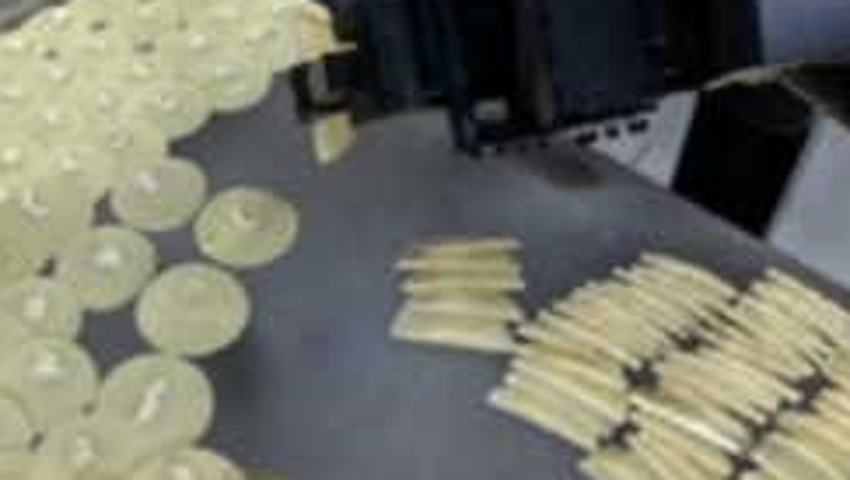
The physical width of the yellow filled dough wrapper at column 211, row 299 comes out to 8.9 cm.
